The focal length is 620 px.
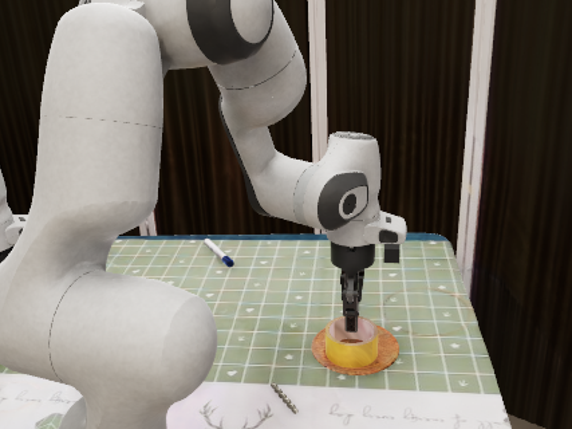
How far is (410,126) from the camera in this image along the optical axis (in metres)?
1.73

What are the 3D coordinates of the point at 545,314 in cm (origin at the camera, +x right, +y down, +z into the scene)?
(68.4, 26.3, 164.3)

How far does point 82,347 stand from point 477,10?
4.166ft

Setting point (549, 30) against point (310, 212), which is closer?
point (310, 212)

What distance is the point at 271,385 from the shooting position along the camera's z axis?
3.340ft

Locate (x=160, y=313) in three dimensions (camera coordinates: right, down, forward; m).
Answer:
(-0.106, 0.083, 0.518)

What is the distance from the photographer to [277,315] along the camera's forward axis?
1.22 metres

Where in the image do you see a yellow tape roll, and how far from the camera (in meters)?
(334, 330), 1.102 meters

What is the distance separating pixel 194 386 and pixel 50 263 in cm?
16.9

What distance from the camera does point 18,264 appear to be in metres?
0.54

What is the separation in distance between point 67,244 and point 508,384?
1563 mm

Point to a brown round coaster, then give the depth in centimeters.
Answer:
(387,359), 106.6 centimeters

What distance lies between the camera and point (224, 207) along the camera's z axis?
2.01 m

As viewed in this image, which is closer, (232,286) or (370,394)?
(370,394)

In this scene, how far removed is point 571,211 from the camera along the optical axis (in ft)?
4.95

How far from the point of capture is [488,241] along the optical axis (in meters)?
1.66

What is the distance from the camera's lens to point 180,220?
6.493 ft

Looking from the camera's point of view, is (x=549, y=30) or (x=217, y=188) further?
(x=217, y=188)

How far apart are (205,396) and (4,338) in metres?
0.51
